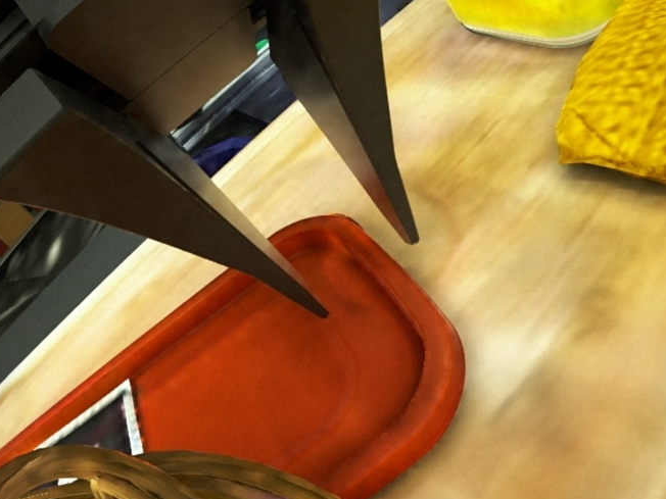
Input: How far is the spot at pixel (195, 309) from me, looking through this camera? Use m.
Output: The spot at pixel (195, 309) is at a depth of 0.209 meters.
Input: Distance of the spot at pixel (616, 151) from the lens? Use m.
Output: The camera depth at the spot at pixel (616, 151) is 0.144 meters.
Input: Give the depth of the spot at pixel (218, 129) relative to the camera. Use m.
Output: From where the picture was taken, the spot at pixel (218, 129) is about 0.618 meters away.
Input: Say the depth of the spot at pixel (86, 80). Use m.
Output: From the viewpoint of this photo, the spot at pixel (86, 80) is 0.101 meters away.
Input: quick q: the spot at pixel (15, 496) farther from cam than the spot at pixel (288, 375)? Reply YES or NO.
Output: NO
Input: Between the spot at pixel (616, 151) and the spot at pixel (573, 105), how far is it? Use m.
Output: In the real scene, the spot at pixel (573, 105) and the spot at pixel (616, 151) are separated by 0.025 meters, point to point.
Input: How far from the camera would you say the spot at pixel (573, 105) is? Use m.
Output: The estimated depth of the spot at pixel (573, 105) from the camera is 0.159 meters.
